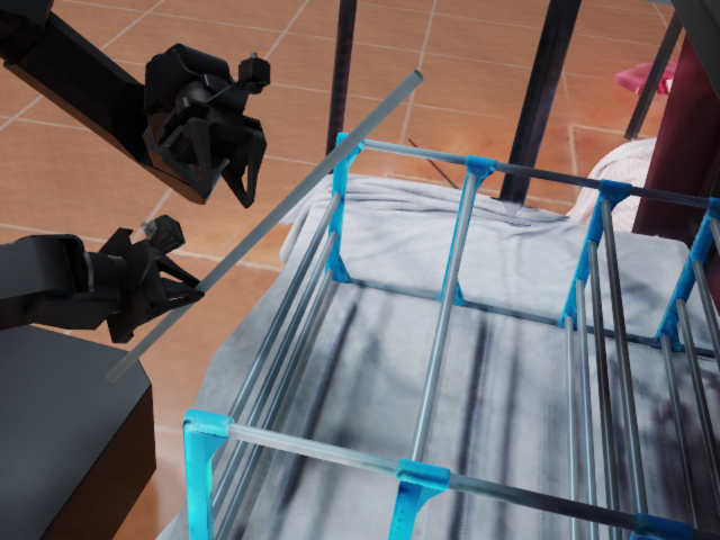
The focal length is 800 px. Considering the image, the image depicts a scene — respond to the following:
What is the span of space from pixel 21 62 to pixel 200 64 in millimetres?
268

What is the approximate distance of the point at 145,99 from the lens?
3.107 ft

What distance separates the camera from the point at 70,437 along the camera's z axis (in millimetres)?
1225

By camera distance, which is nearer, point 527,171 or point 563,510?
point 563,510

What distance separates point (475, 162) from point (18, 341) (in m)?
0.85

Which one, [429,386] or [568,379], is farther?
[568,379]

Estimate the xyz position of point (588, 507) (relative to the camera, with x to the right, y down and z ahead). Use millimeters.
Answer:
(180, 187, 630)

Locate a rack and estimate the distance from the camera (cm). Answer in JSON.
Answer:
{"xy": [295, 197], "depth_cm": 77.6}

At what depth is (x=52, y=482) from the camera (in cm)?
115.3

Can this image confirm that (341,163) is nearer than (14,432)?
Yes

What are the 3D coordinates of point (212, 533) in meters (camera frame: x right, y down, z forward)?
(-0.140, 0.250, 0.759)

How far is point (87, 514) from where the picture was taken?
47.38 inches

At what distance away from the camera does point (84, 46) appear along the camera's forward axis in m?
1.05

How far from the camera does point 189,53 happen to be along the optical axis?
89.3 cm

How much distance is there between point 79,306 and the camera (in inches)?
28.94

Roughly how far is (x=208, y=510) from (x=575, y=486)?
447 mm

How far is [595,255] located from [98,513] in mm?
843

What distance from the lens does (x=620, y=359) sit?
2.691ft
